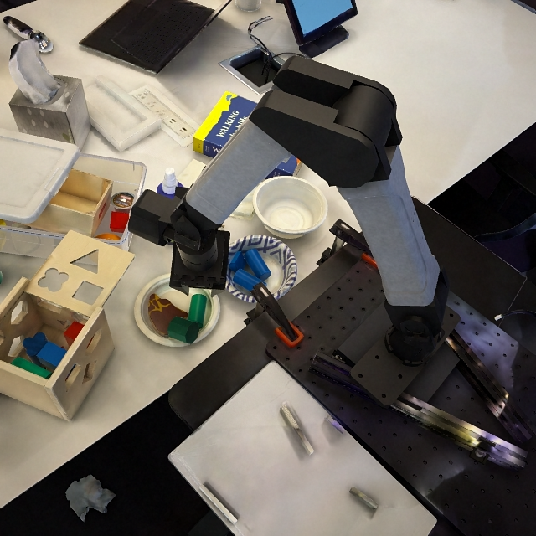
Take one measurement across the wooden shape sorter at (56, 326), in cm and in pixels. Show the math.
Real size ≈ 27.9 cm
Endpoints: (26, 403), (92, 238)
Apparent size = √((92 − 26)² + (403 − 238)²) = 178 px
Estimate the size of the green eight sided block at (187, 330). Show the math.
Real size ≈ 5.3 cm
Endpoints: (169, 325), (198, 334)
Apparent size = √((198 − 169)² + (334 − 325)²) = 30 px
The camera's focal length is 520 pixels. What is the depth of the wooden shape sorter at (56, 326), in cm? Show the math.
Depth = focal length × real size ÷ apparent size = 520 × 27.9 ÷ 178 = 81.5 cm
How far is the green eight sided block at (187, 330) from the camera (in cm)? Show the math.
Depth = focal length × real size ÷ apparent size = 520 × 5.3 ÷ 30 = 91.9 cm
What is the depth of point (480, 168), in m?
2.244
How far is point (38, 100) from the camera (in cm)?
103.7
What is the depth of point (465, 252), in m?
0.938
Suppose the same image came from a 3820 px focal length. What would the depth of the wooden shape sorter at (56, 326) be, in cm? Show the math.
Depth = focal length × real size ÷ apparent size = 3820 × 27.9 ÷ 178 = 598.8 cm
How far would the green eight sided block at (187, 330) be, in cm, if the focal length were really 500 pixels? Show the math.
Depth = focal length × real size ÷ apparent size = 500 × 5.3 ÷ 30 = 88.3 cm
